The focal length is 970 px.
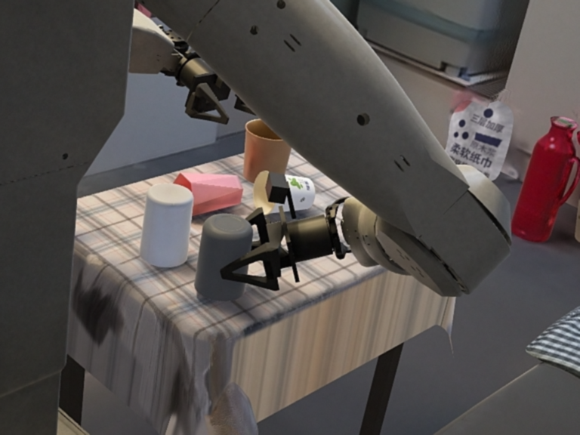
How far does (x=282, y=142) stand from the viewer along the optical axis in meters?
1.65

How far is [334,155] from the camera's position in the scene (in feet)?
2.66

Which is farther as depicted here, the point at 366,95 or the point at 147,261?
the point at 147,261

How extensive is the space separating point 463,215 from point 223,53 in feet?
0.82

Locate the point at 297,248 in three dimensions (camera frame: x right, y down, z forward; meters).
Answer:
(0.011, 0.041, 1.308)

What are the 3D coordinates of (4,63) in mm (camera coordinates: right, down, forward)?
(-287, -155, 969)

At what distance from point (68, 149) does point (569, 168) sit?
1958 millimetres

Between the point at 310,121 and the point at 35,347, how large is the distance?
55.6cm

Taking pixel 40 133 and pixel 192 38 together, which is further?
pixel 40 133

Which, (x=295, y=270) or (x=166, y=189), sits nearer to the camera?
(x=295, y=270)

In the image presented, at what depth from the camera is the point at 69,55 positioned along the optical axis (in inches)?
40.39

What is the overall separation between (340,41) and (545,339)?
44.01 inches

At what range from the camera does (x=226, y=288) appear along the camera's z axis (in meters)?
1.32

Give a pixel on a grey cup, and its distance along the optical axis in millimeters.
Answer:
[217,245], 1286 millimeters

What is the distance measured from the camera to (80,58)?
103.8 cm

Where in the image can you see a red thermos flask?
(545, 175)

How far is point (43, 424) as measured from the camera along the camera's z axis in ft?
4.16

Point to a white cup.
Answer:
[168, 251]

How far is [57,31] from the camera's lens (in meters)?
1.00

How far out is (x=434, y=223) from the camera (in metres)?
0.83
